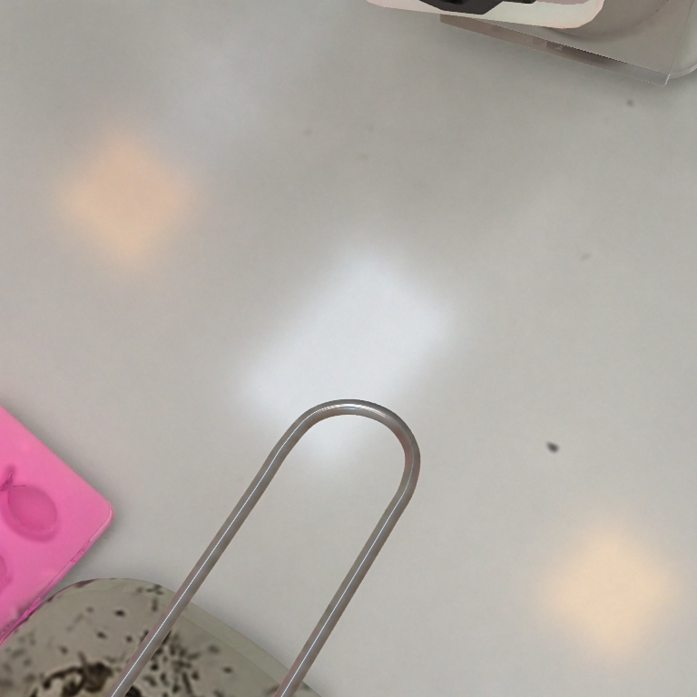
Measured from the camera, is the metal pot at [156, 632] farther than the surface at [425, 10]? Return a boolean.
False
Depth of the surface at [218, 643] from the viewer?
670 millimeters.
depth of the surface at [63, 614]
671 millimeters.
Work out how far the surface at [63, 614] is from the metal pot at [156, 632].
233 millimeters.
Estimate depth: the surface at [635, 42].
699 millimeters.
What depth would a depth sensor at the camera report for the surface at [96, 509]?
686 millimeters.
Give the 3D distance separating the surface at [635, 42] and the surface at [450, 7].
78 millimeters.
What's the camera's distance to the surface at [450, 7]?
651 millimeters.
